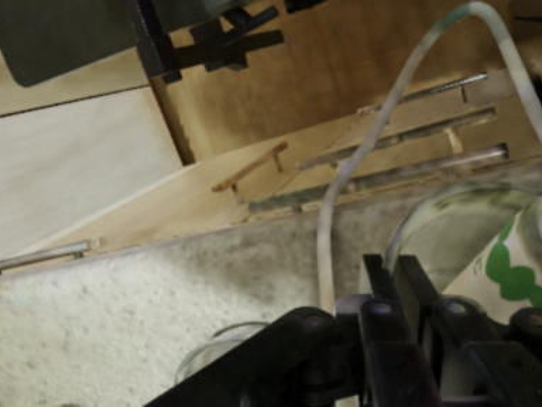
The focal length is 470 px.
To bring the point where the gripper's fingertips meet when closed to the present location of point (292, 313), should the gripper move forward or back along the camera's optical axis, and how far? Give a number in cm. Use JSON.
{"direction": "back", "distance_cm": 4.6}

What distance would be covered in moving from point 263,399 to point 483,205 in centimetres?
12.5

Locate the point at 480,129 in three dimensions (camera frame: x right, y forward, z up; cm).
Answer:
(22.2, 48.6, 7.8)

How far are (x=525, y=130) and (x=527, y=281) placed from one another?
318mm

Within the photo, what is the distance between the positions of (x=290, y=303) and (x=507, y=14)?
937 mm

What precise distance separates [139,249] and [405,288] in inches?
9.05

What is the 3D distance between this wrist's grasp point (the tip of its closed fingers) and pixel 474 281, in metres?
0.041

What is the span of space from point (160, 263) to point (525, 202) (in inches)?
8.61

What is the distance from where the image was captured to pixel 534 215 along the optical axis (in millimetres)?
156

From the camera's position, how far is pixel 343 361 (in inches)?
4.57

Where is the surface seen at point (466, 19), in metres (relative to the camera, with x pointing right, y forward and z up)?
(0.417, 0.980, 0.392)

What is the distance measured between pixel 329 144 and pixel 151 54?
0.458 metres

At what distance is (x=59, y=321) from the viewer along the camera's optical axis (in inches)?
14.56

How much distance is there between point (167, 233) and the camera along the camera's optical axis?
534 mm

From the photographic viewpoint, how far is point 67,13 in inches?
15.00

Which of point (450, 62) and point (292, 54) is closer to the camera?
point (450, 62)

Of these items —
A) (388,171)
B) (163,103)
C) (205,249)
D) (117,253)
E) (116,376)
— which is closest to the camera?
(205,249)

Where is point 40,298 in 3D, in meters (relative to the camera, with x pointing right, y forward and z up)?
(-0.176, 0.369, -0.073)

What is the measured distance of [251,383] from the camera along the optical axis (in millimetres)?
96

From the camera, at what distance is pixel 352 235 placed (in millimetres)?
248

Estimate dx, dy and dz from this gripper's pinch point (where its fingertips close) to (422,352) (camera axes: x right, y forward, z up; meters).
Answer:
(-0.011, -0.073, -0.003)

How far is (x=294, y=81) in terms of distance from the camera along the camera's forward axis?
1175 millimetres

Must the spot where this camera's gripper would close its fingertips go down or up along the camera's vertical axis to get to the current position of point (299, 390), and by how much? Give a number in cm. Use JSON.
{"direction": "down", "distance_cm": 2.0}

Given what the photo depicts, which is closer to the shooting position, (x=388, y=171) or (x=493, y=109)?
(x=388, y=171)

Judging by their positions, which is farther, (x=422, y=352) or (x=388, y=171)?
(x=388, y=171)

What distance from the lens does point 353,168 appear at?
0.276 meters

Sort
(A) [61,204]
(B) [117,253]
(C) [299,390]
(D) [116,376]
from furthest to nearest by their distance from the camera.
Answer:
(A) [61,204]
(D) [116,376]
(B) [117,253]
(C) [299,390]
